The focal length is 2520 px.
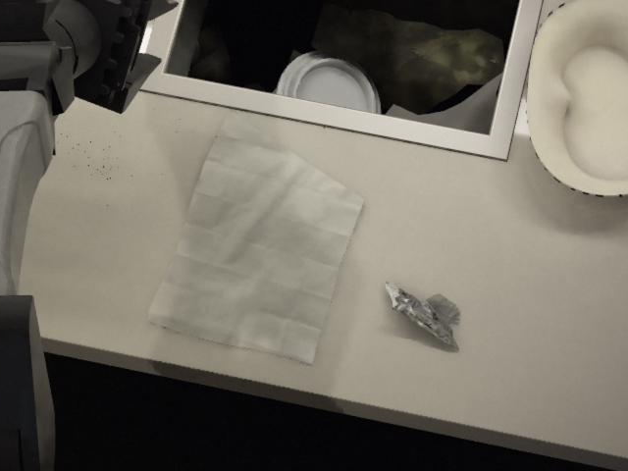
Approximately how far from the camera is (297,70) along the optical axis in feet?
6.88

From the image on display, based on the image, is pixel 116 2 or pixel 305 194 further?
pixel 305 194

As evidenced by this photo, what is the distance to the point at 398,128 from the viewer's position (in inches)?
74.78

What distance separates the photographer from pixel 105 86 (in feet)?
5.85

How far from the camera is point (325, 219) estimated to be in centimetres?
187.5

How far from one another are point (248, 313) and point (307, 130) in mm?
153

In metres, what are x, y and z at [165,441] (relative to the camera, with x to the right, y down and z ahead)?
(-0.134, 0.185, 2.272)

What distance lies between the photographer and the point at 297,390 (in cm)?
183.2

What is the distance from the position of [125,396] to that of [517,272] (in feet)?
1.49

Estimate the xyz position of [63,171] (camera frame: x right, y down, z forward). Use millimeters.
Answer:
(-189, -49, 1905)

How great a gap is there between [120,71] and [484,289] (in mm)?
313

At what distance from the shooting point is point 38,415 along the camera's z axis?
147.2 cm

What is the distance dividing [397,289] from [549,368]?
4.92 inches

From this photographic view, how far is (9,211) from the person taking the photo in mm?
1519

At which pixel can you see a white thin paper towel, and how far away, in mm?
(237, 230), 1875 mm

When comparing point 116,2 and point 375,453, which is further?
point 375,453

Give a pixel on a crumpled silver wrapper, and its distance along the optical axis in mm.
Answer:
[448,313], 1843 mm

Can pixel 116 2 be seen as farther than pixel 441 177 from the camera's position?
No

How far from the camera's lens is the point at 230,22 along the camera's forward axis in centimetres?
225.6
